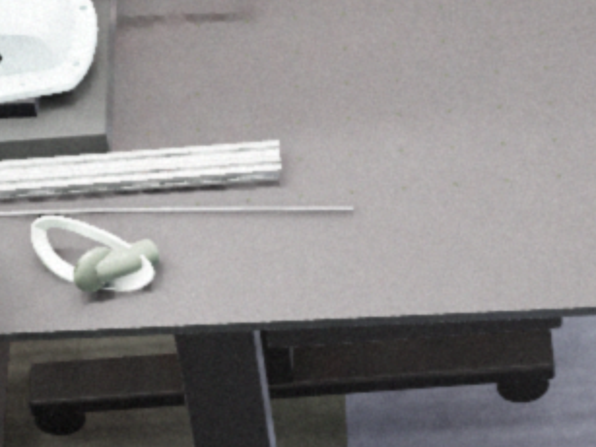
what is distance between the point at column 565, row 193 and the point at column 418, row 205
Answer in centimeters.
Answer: 14 cm.
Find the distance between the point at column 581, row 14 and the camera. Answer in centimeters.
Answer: 277 cm.
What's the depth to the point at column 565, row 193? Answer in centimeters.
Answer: 261 cm.
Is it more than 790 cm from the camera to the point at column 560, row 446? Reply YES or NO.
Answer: NO.
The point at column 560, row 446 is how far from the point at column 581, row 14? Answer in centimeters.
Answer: 85 cm.
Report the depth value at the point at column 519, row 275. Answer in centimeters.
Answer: 254 cm.
